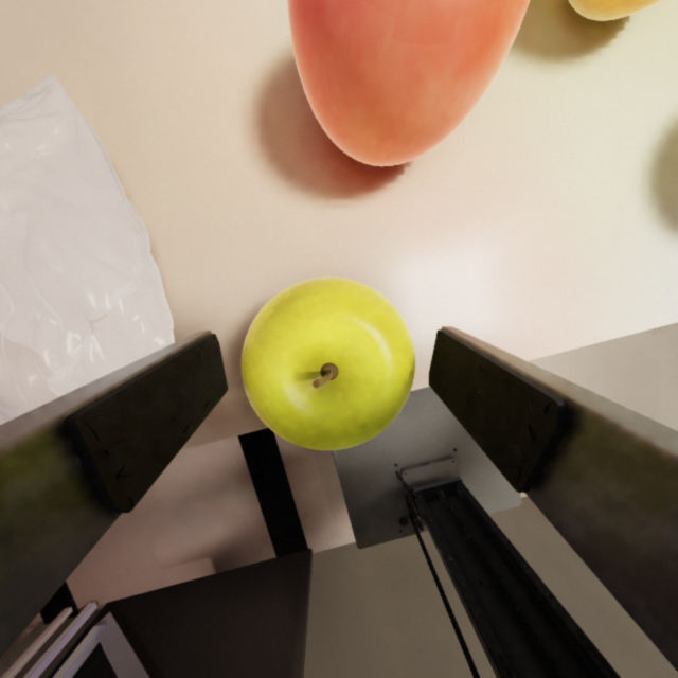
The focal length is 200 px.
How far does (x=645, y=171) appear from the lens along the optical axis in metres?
0.114

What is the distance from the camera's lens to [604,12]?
0.096 meters

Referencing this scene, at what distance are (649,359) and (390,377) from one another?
1714 millimetres

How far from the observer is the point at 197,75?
3.97 inches

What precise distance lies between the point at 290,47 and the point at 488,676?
49.86 inches

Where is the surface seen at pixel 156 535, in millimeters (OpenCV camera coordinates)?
(-848, 912, 951)

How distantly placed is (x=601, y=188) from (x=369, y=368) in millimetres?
173

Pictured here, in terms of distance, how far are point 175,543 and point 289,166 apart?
5.055 ft

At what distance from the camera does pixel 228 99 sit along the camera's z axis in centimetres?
10.2

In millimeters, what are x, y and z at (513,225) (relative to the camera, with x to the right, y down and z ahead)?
(97, -63, 114)

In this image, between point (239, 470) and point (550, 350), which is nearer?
point (550, 350)

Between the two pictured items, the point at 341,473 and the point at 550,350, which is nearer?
the point at 550,350

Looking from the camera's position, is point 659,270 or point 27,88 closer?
point 27,88

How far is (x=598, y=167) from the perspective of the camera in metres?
0.113

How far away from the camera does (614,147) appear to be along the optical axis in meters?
0.112

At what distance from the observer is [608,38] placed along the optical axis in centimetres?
10.7

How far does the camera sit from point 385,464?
620 millimetres
